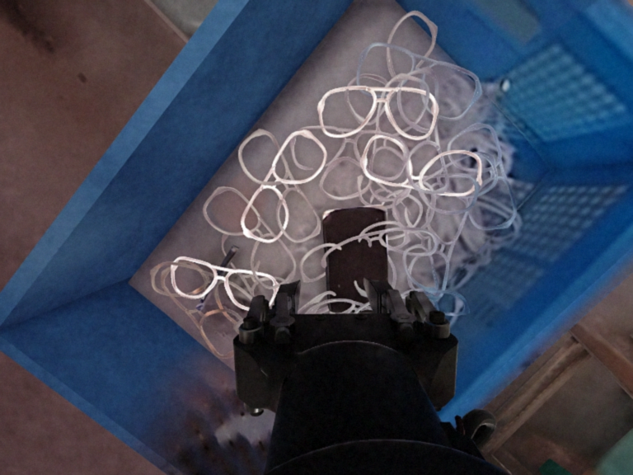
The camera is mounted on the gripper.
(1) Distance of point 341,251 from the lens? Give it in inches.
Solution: Roughly 13.6 in.
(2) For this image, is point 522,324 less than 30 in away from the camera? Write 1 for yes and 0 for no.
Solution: 1
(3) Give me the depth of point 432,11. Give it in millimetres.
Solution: The camera is 349 mm from point 432,11.
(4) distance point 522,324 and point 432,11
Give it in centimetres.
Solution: About 37.3 cm, straight-line.
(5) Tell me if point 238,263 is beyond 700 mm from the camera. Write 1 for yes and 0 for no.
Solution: 0
